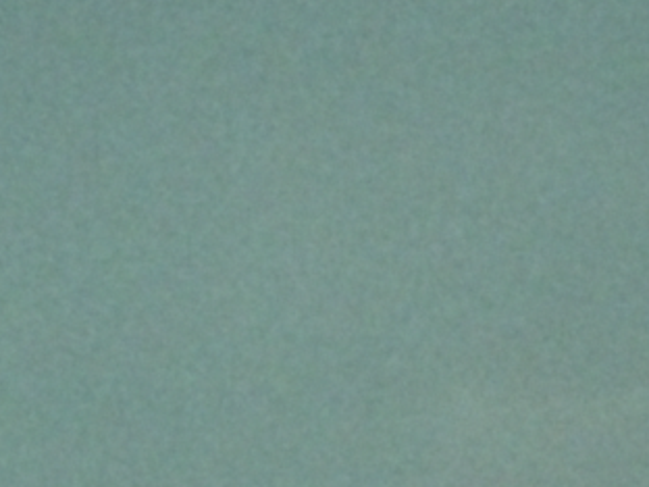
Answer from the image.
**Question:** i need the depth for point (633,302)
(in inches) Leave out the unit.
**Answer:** 5.7

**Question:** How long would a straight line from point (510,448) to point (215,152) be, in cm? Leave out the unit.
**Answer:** 4.0

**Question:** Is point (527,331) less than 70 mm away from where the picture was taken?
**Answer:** No

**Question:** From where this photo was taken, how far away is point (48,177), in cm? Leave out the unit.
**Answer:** 16.1

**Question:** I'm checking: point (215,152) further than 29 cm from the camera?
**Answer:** No

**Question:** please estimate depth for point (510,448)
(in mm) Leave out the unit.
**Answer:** 137

